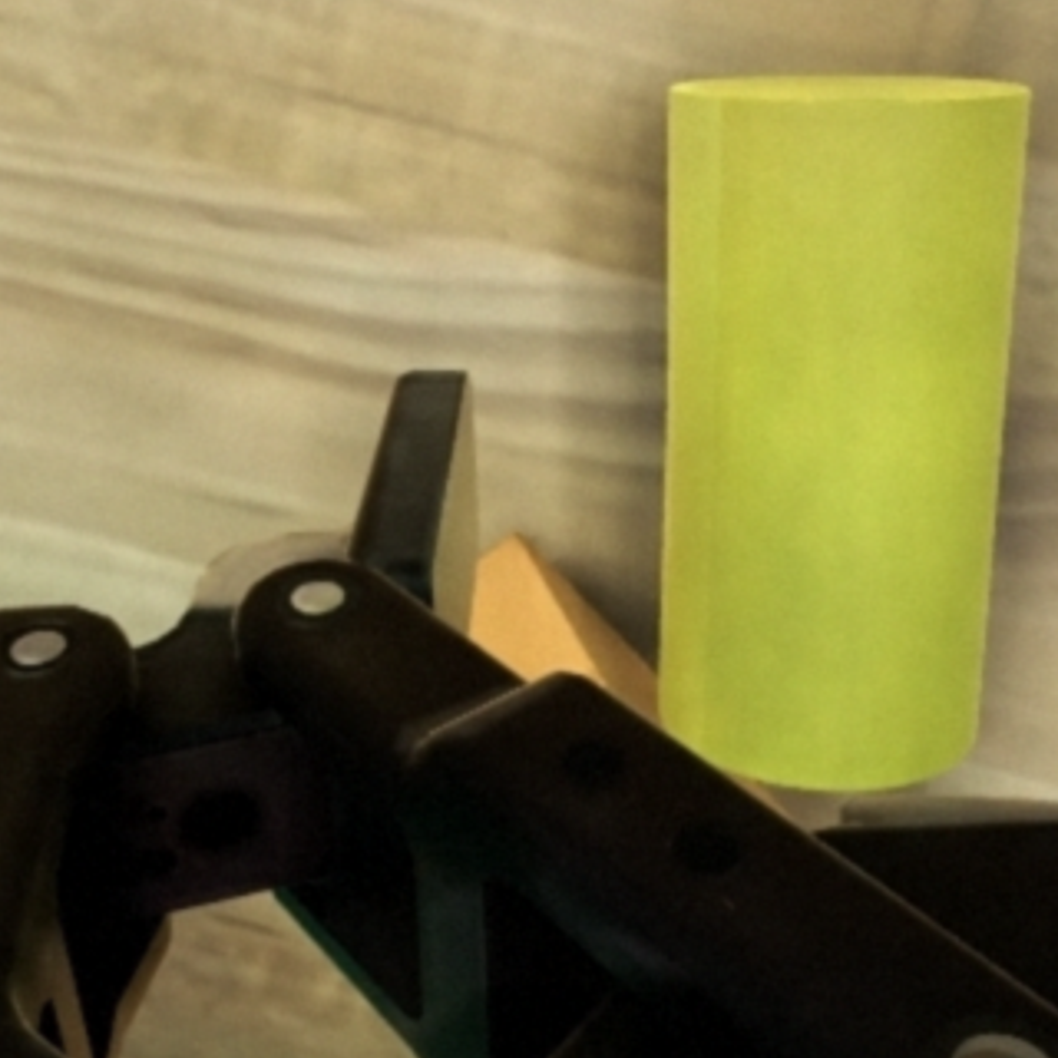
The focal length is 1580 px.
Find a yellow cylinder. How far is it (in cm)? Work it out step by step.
Position in the image: (814, 494)
Opposite edges: (837, 789), (850, 76)
Apparent span = sqrt((850 - 837)**2 + (789 - 76)**2) = 713 px
Real span ~ 7.6 cm
Depth = focal length * real span / apparent span = 1580 * 7.6 / 713 = 16.8 cm
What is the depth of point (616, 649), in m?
0.206
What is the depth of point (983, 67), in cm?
18.7
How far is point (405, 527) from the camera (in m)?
0.123
